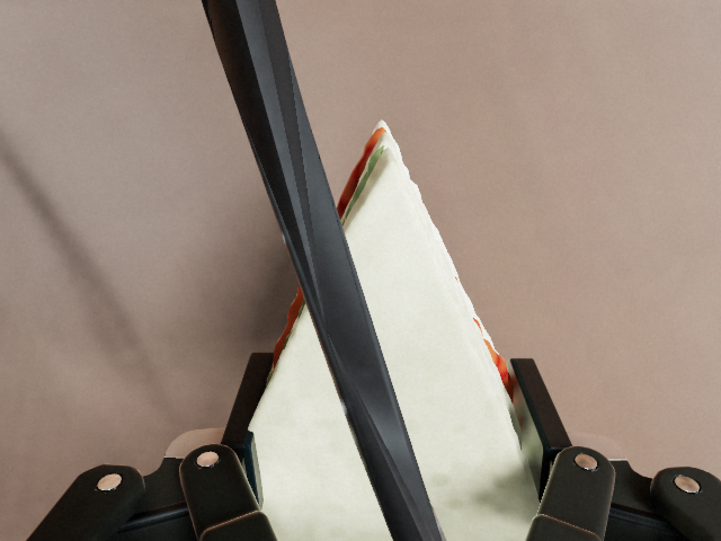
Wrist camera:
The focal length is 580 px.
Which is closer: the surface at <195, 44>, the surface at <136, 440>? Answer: The surface at <195, 44> is nearer.
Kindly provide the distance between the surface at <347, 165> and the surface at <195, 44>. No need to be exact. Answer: Looks like 6 cm.
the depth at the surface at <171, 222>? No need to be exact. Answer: I'd estimate 21 cm.
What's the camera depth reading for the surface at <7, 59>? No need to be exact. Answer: Its depth is about 19 cm.
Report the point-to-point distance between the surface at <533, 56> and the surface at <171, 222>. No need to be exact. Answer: ~14 cm
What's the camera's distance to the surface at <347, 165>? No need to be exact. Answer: The depth is 20 cm.
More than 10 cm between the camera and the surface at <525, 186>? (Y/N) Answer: Y
